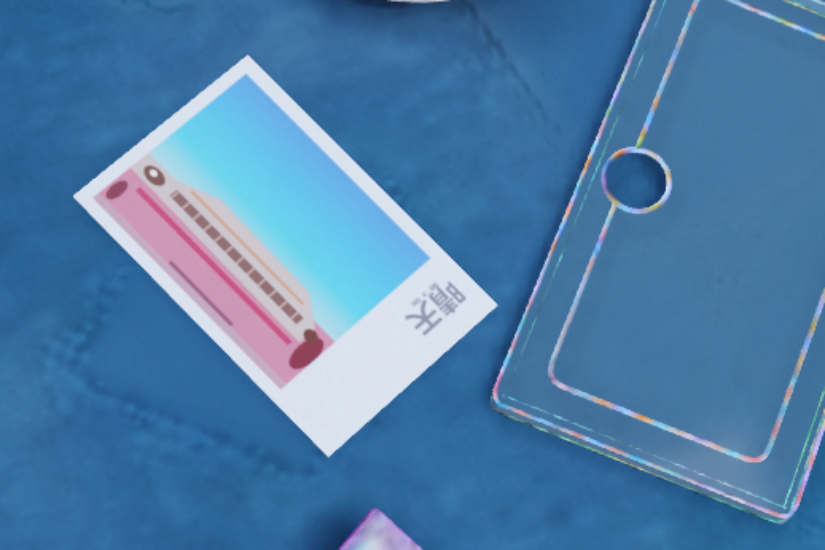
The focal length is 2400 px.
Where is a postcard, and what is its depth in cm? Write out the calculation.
Position in the image: (276, 222)
Edge pixels: (161, 124), (412, 380)
Apparent span = √((412 - 161)² + (380 - 124)²) = 359 px
True span ≈ 13.7 cm
Distance from the camera = focal length · true span / apparent span = 2400 · 13.7 / 359 = 91.6 cm
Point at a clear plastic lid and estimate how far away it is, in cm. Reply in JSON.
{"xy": [790, 107], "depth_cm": 93.3}
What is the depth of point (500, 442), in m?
0.885
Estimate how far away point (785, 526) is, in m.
0.887
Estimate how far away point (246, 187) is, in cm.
90.5
